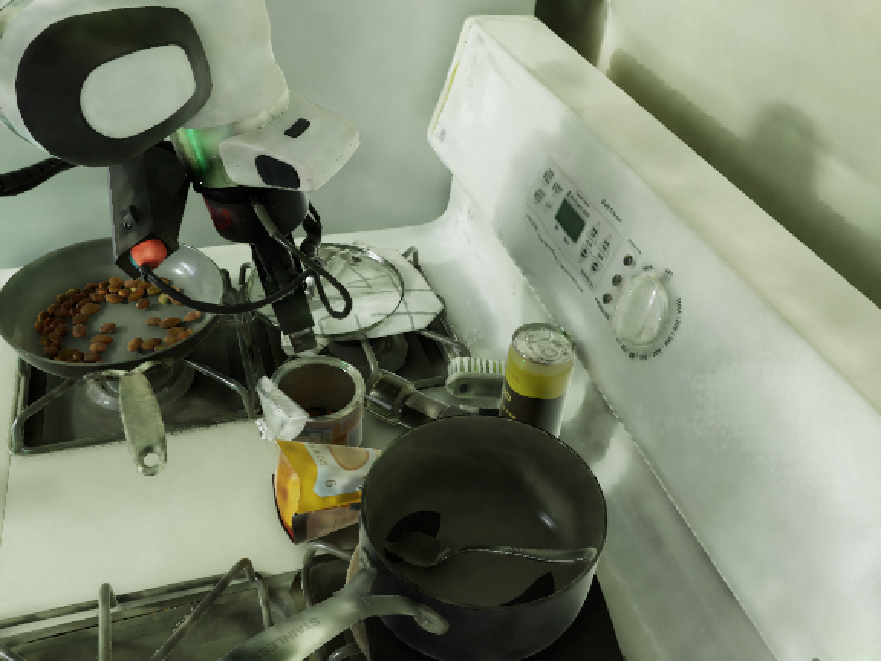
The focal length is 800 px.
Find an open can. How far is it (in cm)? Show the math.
Pixel: (292, 423)
Edge pixels: (261, 405), (362, 399)
Span in the image = √((362 - 261)² + (405 - 399)²) = 101 px
Real span ≈ 9.0 cm
Depth = focal length · real span / span in the image = 800 · 9.0 / 101 = 71.3 cm
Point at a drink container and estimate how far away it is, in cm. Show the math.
Pixel: (522, 393)
Edge pixels: (504, 369), (570, 383)
Span in the image = √((570 - 504)² + (383 - 369)²) = 67 px
Real span ≈ 5.5 cm
Depth = focal length · real span / span in the image = 800 · 5.5 / 67 = 65.7 cm
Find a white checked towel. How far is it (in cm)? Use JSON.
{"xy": [422, 314], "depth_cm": 84.3}
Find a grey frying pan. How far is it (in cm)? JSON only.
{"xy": [39, 286], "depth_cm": 80.5}
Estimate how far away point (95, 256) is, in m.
0.844
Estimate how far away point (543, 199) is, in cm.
73.6
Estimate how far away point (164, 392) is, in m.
0.805
